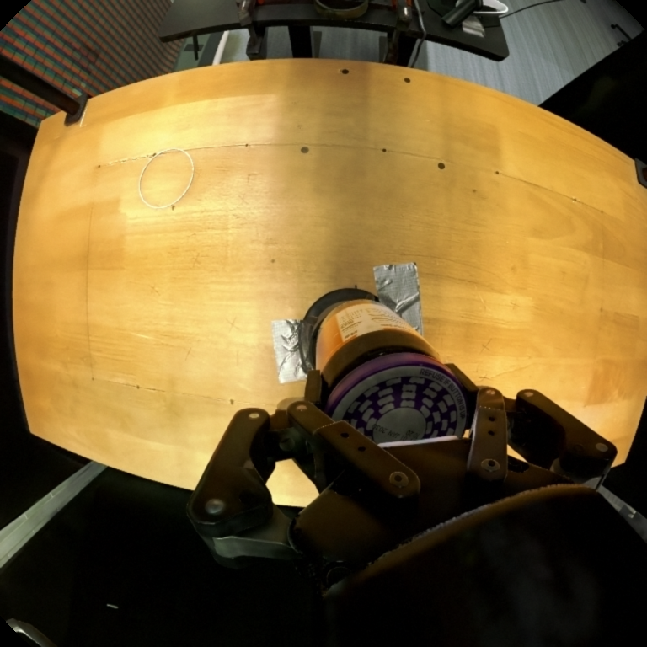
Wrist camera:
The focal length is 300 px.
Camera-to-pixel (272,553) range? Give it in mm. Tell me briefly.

Around 64 millimetres.

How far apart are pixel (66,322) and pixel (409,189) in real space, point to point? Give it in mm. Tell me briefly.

Roughly 497 millimetres.

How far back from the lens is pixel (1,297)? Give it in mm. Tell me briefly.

About 344 millimetres.

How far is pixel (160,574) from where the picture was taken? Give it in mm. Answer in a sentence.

I'd estimate 375 millimetres.

